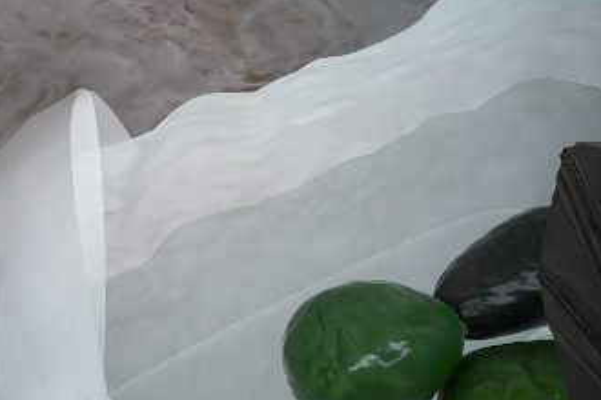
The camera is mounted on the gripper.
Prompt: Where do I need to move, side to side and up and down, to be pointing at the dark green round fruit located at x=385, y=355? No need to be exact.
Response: Right: 9 cm; down: 24 cm.

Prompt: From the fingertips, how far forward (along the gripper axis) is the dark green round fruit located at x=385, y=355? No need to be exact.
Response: About 25 cm.

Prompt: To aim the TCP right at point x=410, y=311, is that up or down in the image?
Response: Down.

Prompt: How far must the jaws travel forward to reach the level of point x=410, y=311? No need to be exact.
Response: About 26 cm.

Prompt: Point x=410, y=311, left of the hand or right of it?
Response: Right.

